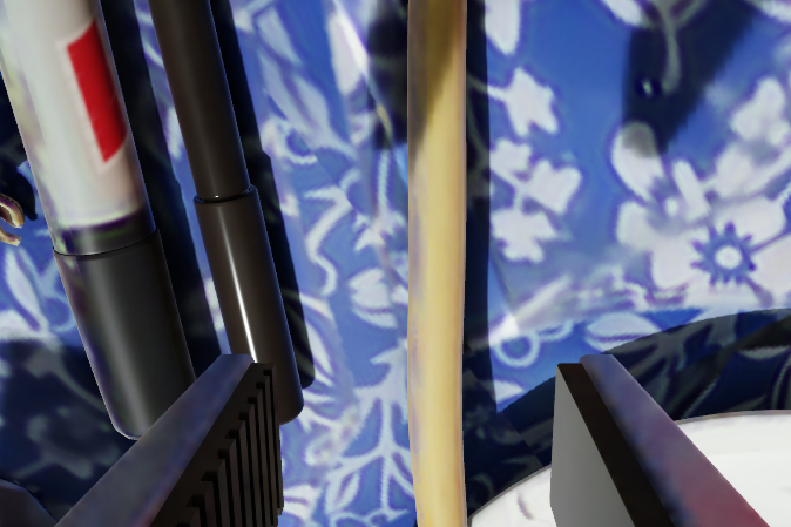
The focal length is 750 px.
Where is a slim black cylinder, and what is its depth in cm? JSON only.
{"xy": [265, 340], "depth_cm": 14.4}
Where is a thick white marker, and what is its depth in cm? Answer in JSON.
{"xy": [97, 193], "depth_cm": 12.6}
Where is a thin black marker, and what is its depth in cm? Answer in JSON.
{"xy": [198, 60], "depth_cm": 12.3}
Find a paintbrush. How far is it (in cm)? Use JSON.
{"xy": [444, 399], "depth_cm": 13.5}
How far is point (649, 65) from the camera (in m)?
0.13
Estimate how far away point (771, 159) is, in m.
0.14
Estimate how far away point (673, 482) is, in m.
0.06
